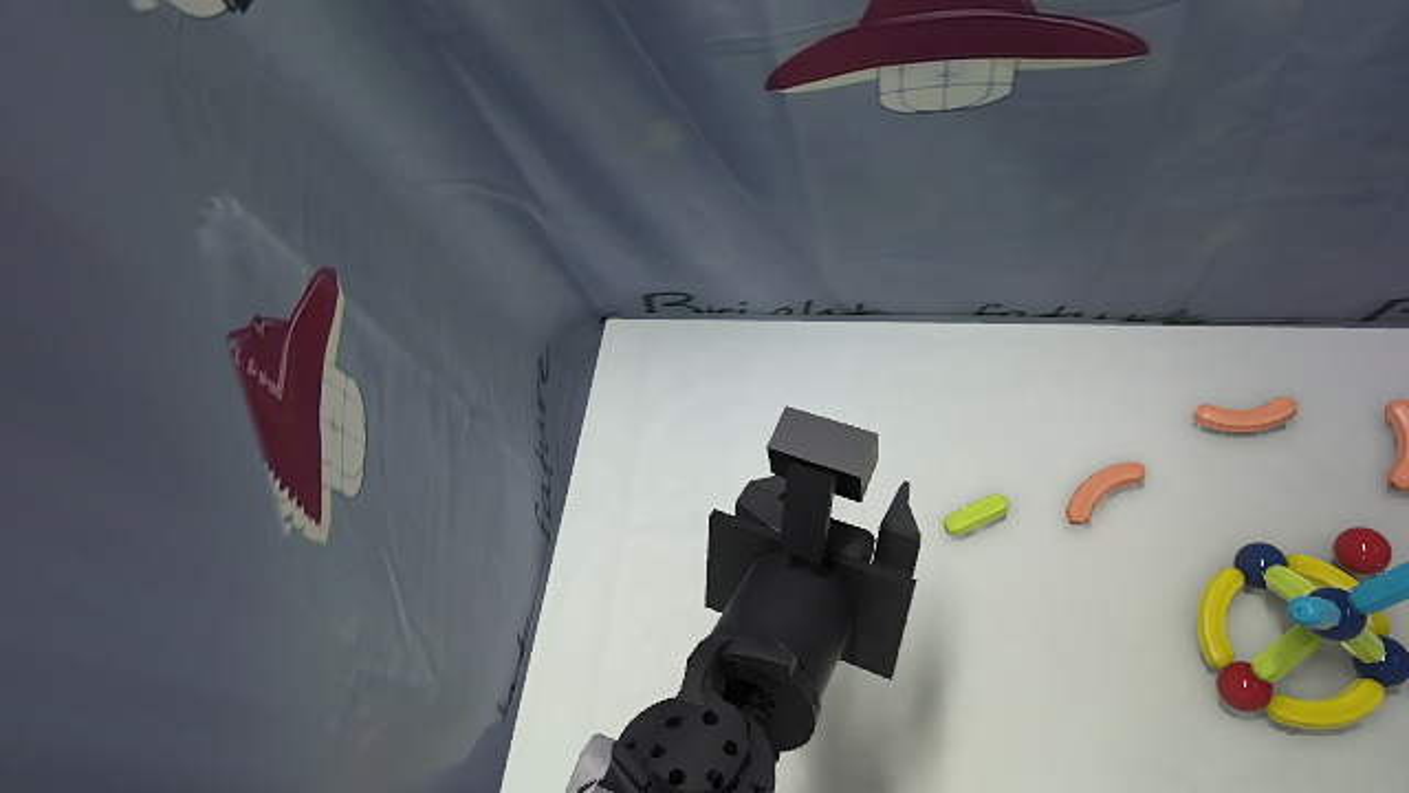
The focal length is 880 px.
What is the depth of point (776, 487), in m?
0.452
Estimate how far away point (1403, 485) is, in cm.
66.1
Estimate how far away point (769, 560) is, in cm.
42.0
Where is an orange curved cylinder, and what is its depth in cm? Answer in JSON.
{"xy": [1128, 472], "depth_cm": 70.7}
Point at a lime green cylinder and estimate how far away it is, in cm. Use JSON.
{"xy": [982, 516], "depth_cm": 71.9}
